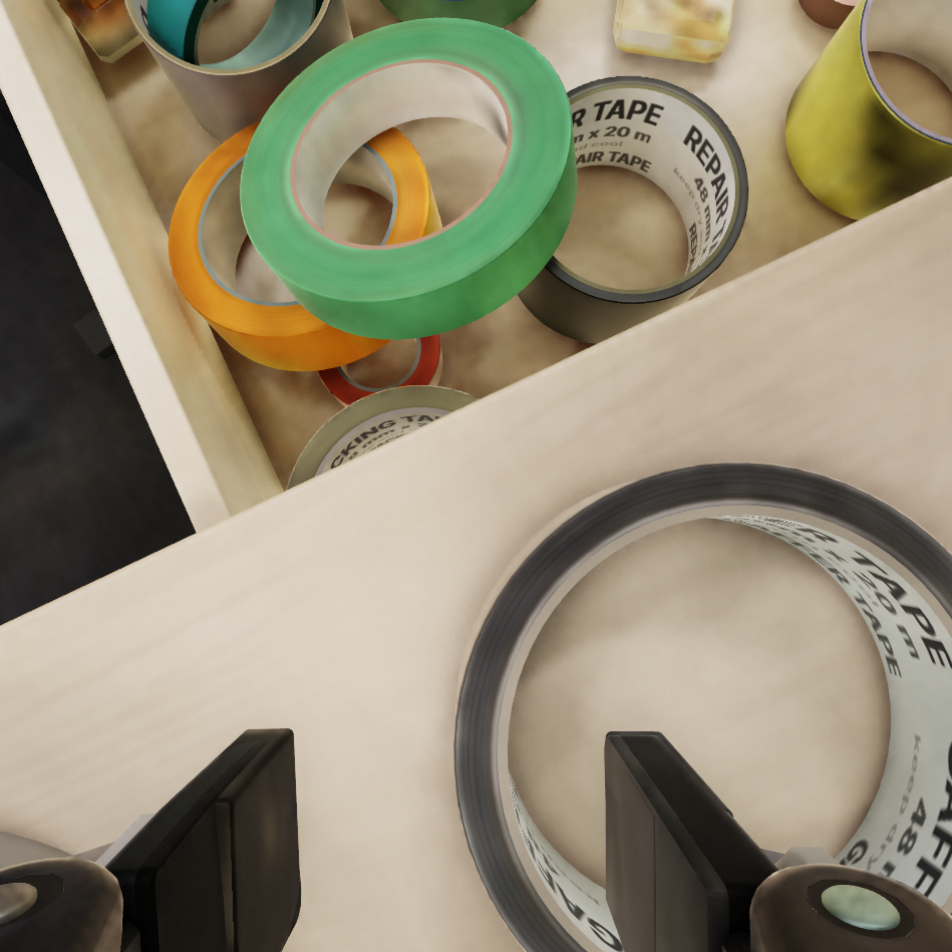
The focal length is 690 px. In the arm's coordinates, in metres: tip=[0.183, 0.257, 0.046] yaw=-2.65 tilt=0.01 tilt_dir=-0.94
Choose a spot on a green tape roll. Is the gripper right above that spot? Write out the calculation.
Green tape roll: at (321, 140)
Going straight down, the gripper lands at: (453, 748)
Gap right in the picture ≈ -0.052 m
Gap up in the picture ≈ 0.174 m
Picture right, in the arm's axes = (cos(yaw), sin(yaw)) = (cos(-2.65), sin(-2.65)) = (-0.882, -0.472)
Picture up, in the arm's axes = (-sin(yaw), cos(yaw)) = (0.472, -0.882)
Move = gap right × picture right + gap up × picture up = -0.052 × (-0.882, -0.472) + 0.174 × (0.472, -0.882) = (0.128, -0.129) m
Goal = tip + move = (0.183, 0.257) + (0.128, -0.129) = (0.311, 0.128) m
Distance to move = √(0.128² + (-0.129)²) = 0.182 m
Lined up (within 0.02 m)? 0.182 ≥ 0.02, so no
